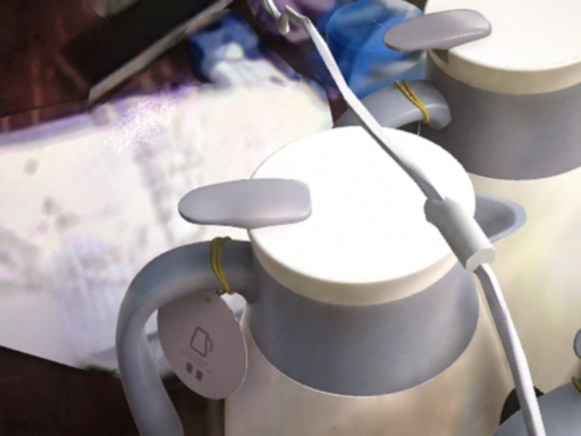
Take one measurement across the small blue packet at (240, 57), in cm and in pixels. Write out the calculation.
Real span ~ 5.7 cm
Endpoints: (214, 83), (260, 38)
Span in the image = sqrt((260 - 214)**2 + (83 - 38)**2) = 64 px
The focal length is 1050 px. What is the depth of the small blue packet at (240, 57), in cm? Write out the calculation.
Distance = focal length * real span / span in the image = 1050 * 5.7 / 64 = 93.5 cm
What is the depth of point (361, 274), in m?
0.375
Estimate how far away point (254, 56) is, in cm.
88.6
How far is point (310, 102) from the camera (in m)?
0.849
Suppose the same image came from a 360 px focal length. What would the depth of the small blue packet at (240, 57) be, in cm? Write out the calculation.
Distance = focal length * real span / span in the image = 360 * 5.7 / 64 = 32.1 cm
